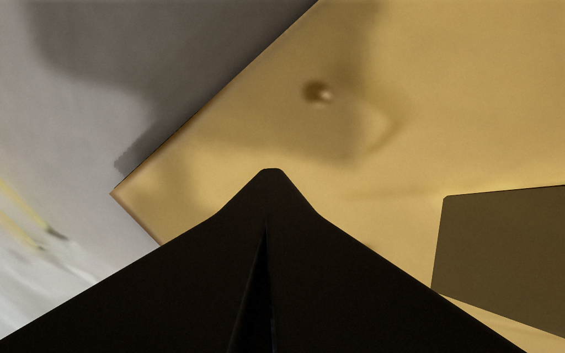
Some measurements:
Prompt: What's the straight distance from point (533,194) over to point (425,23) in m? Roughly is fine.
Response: Around 0.06 meters

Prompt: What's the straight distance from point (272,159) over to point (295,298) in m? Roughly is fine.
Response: Around 0.13 meters

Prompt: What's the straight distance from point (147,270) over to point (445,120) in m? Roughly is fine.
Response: Around 0.11 meters

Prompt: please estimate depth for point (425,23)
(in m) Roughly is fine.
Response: Around 0.13 meters

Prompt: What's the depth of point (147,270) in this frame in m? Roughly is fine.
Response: Around 0.05 meters

